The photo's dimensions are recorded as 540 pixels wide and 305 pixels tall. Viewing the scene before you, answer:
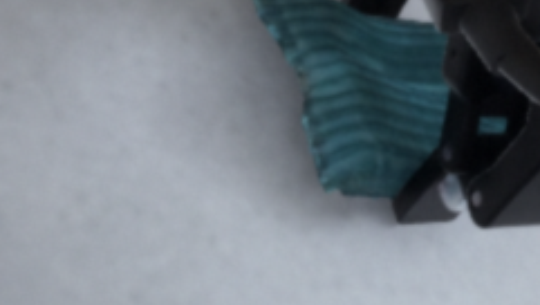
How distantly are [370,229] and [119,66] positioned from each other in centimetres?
9.3

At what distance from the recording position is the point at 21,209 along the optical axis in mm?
251

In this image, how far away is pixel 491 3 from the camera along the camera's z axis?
0.422 feet

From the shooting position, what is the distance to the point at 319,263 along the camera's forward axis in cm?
29.2

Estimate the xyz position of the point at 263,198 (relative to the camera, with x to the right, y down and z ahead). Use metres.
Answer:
(-0.002, 0.014, 0.294)

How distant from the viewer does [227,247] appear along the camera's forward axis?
0.912ft

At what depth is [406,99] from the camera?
32.2 centimetres

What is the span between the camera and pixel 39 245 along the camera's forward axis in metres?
0.25

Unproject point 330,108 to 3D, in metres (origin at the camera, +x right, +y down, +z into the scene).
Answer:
(0.018, -0.013, 0.297)

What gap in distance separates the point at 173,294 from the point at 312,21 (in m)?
0.10

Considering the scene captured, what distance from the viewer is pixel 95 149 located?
27.3 cm

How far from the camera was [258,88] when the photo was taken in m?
0.32

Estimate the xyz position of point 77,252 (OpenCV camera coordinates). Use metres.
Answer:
(-0.048, 0.025, 0.253)

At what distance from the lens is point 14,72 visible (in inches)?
10.72

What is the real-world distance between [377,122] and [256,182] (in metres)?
0.04
